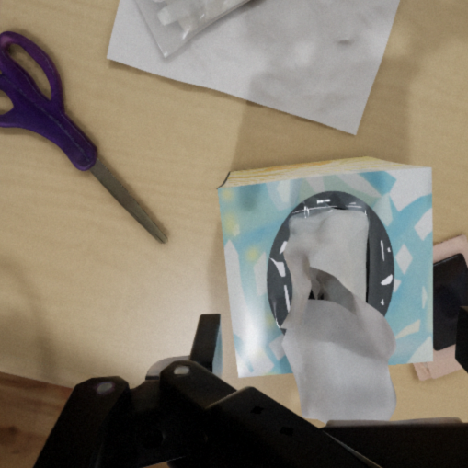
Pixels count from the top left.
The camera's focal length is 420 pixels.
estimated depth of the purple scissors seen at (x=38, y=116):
0.329 metres
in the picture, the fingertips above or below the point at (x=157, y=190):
below
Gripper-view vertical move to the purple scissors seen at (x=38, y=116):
up
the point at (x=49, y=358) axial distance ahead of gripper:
0.193 metres
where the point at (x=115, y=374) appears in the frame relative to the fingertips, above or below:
below
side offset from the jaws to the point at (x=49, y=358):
0.214 metres to the left
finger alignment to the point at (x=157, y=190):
0.109 metres to the left, 0.028 metres up
